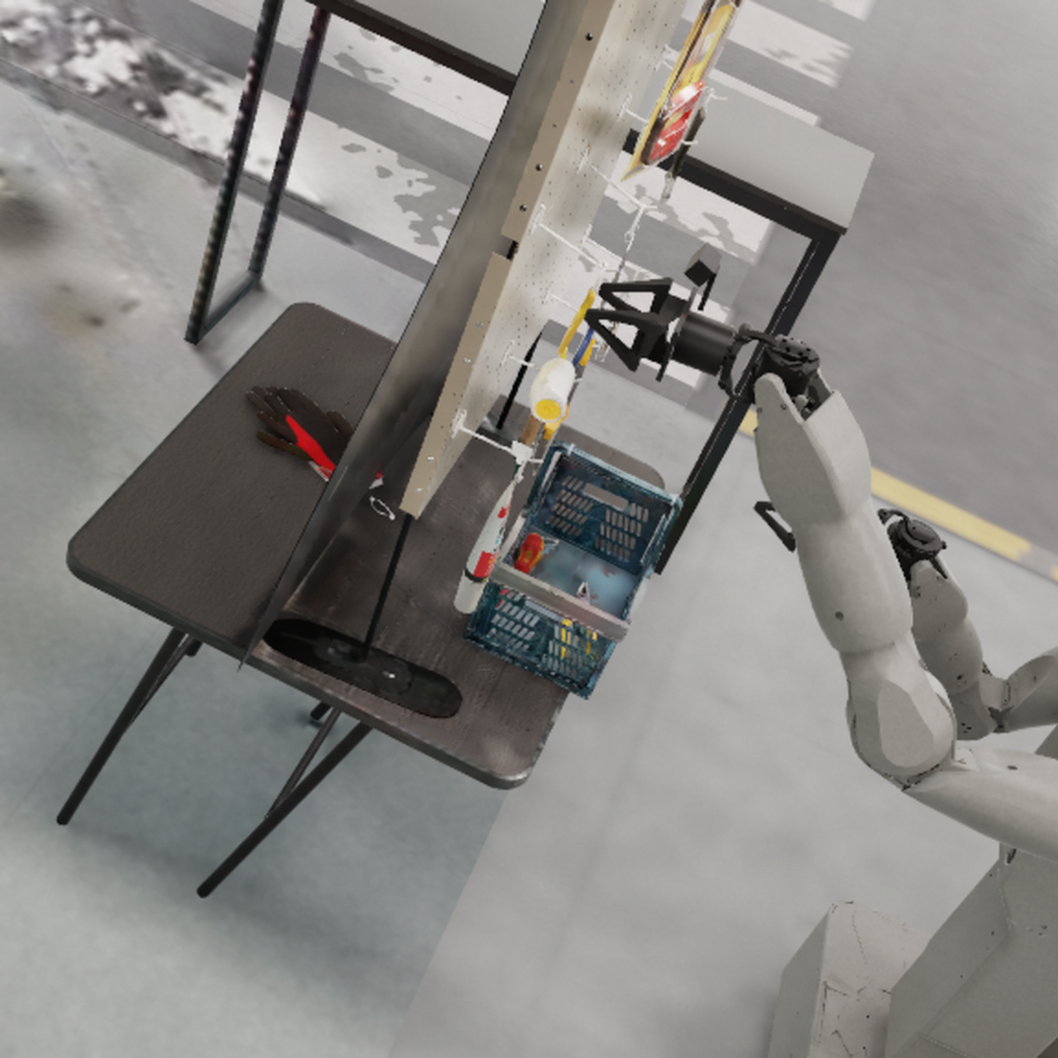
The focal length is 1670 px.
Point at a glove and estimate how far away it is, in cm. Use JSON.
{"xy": [287, 410], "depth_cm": 249.1}
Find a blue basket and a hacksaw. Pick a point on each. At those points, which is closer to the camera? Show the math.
Blue basket: at (614, 608), depth ≈ 241.3 cm
Hacksaw: at (682, 81), depth ≈ 175.0 cm
Depths: 175.0 < 241.3
Answer: hacksaw
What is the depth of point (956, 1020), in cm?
239.1
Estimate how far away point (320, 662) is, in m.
2.163
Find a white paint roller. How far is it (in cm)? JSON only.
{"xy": [557, 371], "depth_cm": 187.9}
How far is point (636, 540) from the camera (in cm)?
244.5
